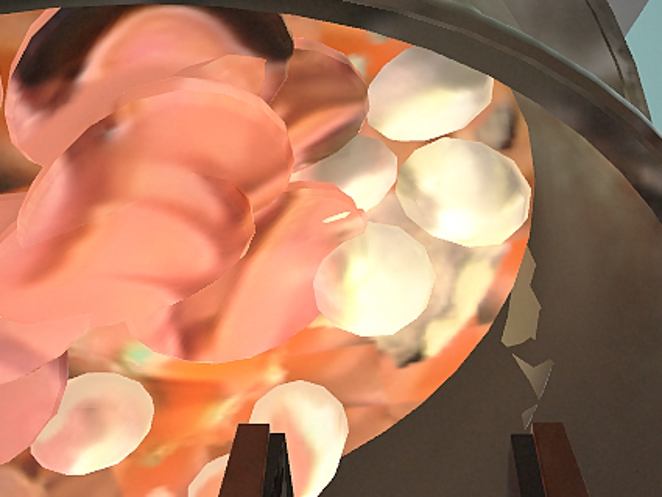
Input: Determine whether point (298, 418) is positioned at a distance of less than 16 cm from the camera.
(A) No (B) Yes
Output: A
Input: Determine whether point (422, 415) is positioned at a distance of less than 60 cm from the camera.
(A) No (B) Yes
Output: B
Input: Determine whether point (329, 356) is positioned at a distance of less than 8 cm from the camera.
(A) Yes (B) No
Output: B
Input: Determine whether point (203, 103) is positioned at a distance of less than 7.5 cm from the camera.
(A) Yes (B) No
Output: B
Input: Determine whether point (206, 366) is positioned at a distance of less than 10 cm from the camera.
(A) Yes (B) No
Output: B
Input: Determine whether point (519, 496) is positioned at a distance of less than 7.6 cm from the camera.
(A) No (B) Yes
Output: A
